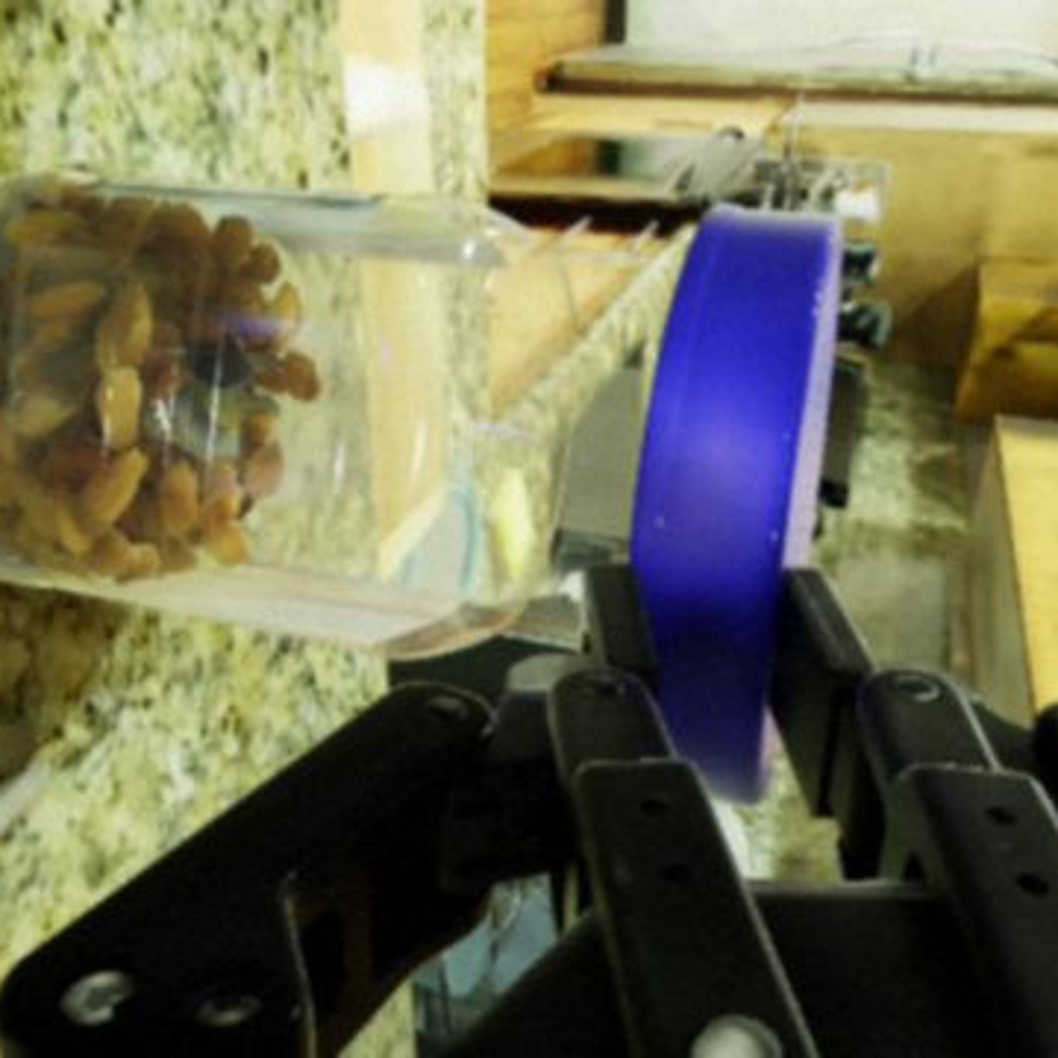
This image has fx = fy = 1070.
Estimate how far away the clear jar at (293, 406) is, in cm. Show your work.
Real size ≈ 10.7 cm
Opposite edges: (260, 631), (326, 191)
Size in the image = √((326 − 260)² + (631 − 191)²) = 445 px
Depth = focal length × real size ÷ size in the image = 1070 × 10.7 ÷ 445 = 25.7 cm
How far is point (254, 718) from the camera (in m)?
0.467
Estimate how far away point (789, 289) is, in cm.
16.7
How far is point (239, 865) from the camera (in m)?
0.093
